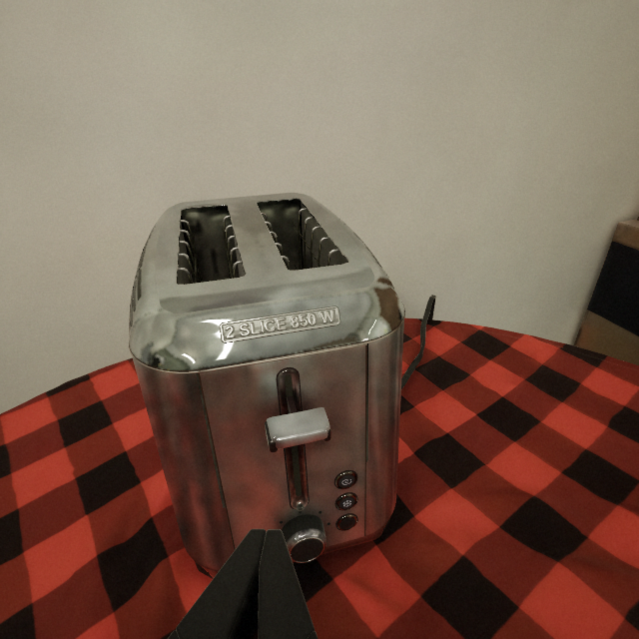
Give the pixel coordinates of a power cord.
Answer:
(429, 307)

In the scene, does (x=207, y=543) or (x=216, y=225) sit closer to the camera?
(x=207, y=543)

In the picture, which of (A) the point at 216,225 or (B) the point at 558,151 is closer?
(A) the point at 216,225

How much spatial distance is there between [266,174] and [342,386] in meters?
0.374

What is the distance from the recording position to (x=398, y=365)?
23.2cm

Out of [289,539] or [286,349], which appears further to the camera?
[289,539]

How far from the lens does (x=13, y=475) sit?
1.123ft

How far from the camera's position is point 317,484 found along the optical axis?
23.9cm

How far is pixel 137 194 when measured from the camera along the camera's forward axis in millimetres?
472

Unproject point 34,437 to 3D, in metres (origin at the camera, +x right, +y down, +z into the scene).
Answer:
(-0.257, 0.107, 0.377)

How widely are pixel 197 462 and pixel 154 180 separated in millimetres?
367

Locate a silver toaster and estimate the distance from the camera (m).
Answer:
[319, 347], 0.201 m

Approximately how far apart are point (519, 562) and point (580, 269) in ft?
2.353

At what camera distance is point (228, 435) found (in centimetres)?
20.9

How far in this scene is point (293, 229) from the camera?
360mm

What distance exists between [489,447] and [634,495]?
0.105m

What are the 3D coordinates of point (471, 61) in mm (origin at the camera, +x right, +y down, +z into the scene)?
(195, -331, 536)

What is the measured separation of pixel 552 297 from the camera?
0.835 metres

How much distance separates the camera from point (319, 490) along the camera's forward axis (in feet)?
0.794
